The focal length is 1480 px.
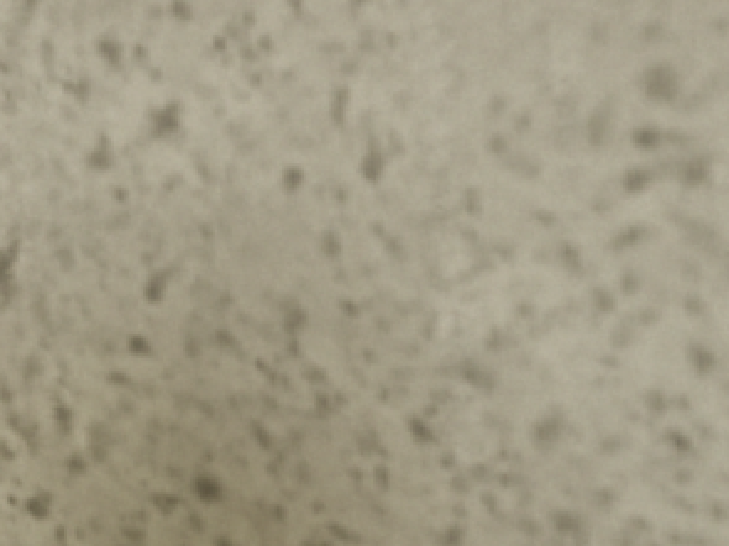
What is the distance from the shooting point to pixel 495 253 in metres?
0.27

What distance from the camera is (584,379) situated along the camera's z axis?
26.5 centimetres

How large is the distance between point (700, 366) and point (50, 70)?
0.490ft

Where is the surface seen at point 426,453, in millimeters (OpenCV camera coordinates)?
(12, 34, 285)

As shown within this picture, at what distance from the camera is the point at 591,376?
0.866 ft

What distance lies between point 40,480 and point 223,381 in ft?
0.20

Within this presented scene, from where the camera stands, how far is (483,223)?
26.9 cm

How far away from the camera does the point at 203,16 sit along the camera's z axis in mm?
290

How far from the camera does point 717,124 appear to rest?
0.24 metres

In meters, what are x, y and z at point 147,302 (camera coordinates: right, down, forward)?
(-0.046, 0.006, 0.312)

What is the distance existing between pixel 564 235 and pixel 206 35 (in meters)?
0.08

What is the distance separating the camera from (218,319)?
0.30 meters

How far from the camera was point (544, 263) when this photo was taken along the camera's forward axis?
0.867ft

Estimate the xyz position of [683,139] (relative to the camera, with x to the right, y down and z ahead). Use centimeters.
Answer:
(5.3, -2.2, 24.7)

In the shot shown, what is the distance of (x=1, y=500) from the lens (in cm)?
34.6
